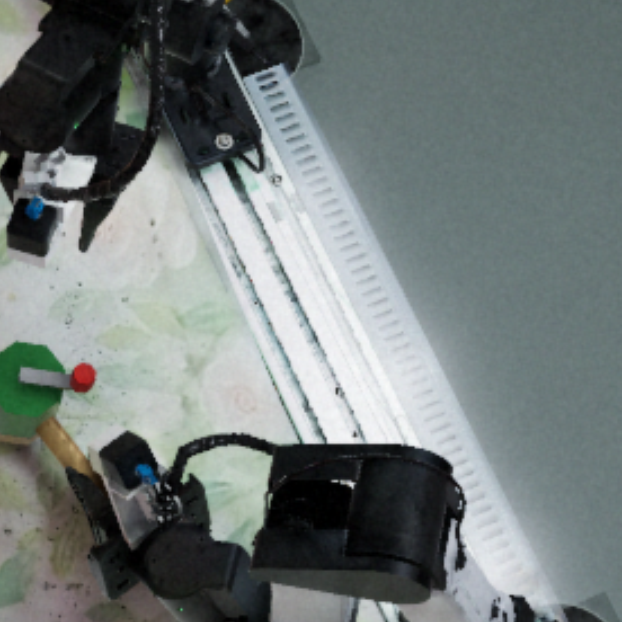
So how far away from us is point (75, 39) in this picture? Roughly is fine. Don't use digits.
One hundred ninety-three centimetres
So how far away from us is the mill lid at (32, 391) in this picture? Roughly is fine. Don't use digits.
Two hundred fourteen centimetres
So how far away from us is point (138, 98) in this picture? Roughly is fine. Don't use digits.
Two hundred thirty-five centimetres
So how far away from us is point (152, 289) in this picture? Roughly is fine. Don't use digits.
Two hundred twenty-eight centimetres
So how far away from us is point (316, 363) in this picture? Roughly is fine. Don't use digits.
Two hundred twenty-seven centimetres
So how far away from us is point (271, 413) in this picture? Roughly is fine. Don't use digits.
Two hundred twenty-five centimetres
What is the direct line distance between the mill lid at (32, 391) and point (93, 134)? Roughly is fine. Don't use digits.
Twenty-four centimetres
